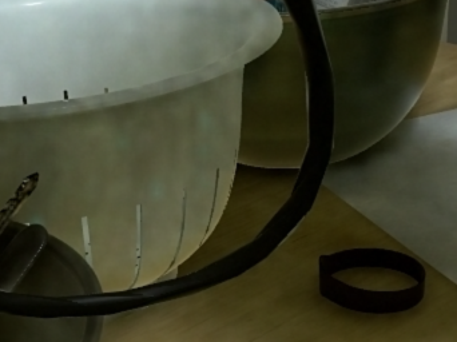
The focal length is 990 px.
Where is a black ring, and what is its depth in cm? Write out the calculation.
Location: (405, 298)
Edge pixels: (319, 281), (424, 281)
Apparent span = 424 - 319 = 105 px
True span: about 5.9 cm
Distance from the camera = focal length * true span / apparent span = 990 * 5.9 / 105 = 55.6 cm
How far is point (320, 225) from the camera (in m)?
0.668
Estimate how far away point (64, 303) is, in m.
0.243
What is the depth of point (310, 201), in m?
0.224
